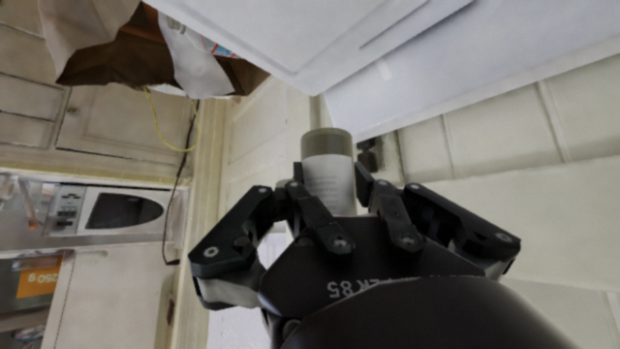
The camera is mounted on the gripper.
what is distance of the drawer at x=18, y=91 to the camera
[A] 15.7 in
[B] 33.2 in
B
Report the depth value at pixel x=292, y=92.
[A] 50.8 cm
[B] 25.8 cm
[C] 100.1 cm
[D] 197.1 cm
A
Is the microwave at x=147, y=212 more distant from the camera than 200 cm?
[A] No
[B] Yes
A
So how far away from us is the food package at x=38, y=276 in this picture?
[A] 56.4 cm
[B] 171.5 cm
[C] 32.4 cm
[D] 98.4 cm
D
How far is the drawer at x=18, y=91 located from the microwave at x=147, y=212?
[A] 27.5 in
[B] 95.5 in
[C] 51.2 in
A
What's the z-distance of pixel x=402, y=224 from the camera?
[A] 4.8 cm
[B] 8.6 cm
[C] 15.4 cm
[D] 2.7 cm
B
